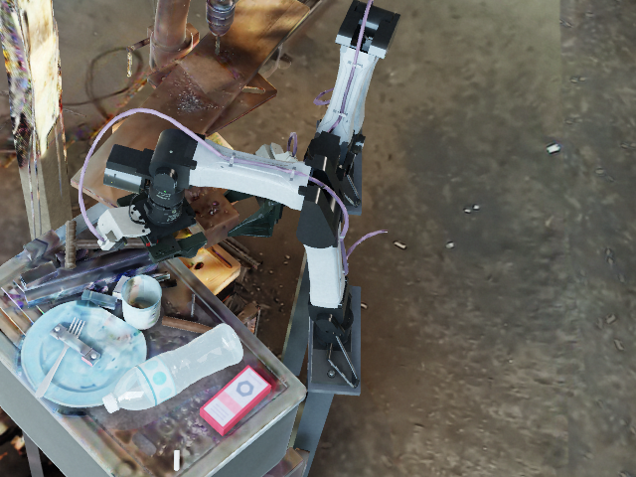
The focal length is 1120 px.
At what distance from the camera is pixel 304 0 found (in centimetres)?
371.4

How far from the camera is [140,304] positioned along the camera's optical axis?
2.074 metres

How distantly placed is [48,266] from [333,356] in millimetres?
547

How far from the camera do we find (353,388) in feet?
6.662

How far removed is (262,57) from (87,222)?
640 mm

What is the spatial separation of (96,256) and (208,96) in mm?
378

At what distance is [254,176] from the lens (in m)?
1.707

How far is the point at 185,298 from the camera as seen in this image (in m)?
2.100

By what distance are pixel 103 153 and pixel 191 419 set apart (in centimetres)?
51.4

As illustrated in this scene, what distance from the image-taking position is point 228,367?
2.034 metres

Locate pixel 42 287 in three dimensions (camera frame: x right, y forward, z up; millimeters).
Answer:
(-503, 2044, -90)

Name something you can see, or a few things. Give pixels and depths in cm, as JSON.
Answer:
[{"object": "rusty drill press table", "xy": [225, 119], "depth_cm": 217.7}, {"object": "cup", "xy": [142, 301], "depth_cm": 207.8}, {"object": "short square tube", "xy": [111, 302], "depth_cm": 205.2}, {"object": "small red carton", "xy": [238, 399], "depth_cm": 197.1}, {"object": "light blue plate", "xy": [115, 338], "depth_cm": 203.2}, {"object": "clear water bottle", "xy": [182, 368], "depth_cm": 194.2}]

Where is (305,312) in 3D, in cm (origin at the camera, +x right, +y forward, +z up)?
(-3.1, 278.5, -18.4)

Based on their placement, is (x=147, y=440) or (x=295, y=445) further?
(x=295, y=445)

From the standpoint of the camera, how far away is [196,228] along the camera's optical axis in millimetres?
1983

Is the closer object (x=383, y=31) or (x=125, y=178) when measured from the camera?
(x=125, y=178)

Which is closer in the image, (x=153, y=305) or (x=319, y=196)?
(x=319, y=196)

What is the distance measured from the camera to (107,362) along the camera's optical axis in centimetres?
200.3
